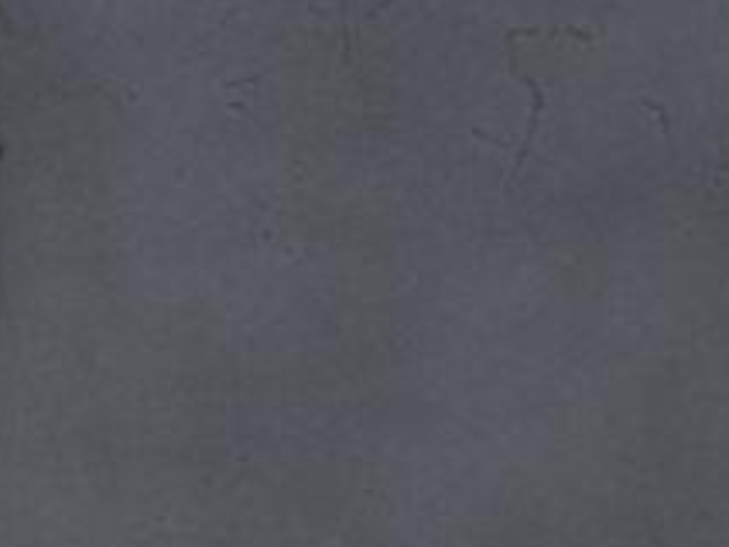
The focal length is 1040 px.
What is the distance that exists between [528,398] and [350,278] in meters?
0.06

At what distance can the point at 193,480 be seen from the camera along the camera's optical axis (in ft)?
0.86

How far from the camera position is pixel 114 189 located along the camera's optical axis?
0.672 feet

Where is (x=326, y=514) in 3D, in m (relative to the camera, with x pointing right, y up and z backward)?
(-0.012, -0.064, -0.283)

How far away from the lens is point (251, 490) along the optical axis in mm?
270

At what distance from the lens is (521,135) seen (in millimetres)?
222

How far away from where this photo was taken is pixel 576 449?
0.29 meters

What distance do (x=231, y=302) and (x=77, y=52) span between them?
7.0cm

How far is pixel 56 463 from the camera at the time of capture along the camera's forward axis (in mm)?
248

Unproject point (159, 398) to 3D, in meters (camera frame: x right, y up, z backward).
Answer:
(-0.049, -0.030, -0.243)

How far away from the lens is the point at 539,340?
26.1cm

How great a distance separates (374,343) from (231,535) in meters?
0.07

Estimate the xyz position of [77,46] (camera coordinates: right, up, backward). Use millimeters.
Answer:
(-53, 42, -184)

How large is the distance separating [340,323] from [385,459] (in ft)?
0.16

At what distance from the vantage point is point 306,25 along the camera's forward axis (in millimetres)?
194

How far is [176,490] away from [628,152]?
13.5 cm

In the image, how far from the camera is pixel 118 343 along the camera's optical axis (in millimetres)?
230
